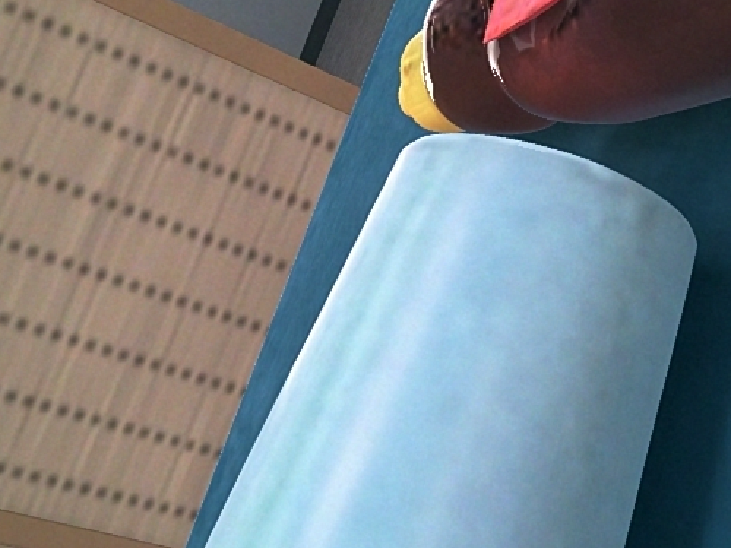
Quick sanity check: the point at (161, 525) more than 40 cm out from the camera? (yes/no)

yes

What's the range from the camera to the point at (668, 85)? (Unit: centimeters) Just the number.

15.3

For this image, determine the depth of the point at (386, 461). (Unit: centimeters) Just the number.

12.8

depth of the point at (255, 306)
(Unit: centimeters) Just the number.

67.7

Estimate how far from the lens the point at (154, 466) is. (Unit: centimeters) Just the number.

66.2

